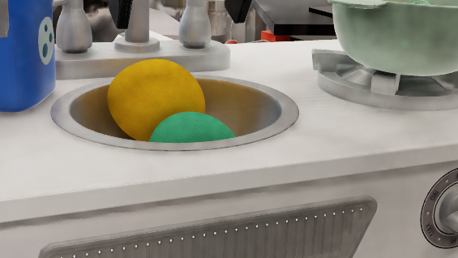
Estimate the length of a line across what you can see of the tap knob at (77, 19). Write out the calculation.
Actual size ≈ 2.3 cm
Opposite edges: (57, 21), (88, 19)
Apparent size = √((88 - 57)² + (21 - 19)²) = 31 px
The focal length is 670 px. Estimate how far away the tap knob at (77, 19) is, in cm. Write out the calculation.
Distance = focal length · actual size / apparent size = 670 · 2.3 / 31 = 49.7 cm
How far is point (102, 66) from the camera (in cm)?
52.0
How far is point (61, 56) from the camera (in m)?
0.517
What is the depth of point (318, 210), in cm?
39.2
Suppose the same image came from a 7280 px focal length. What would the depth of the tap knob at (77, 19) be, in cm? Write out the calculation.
Distance = focal length · actual size / apparent size = 7280 · 2.3 / 31 = 540.1 cm
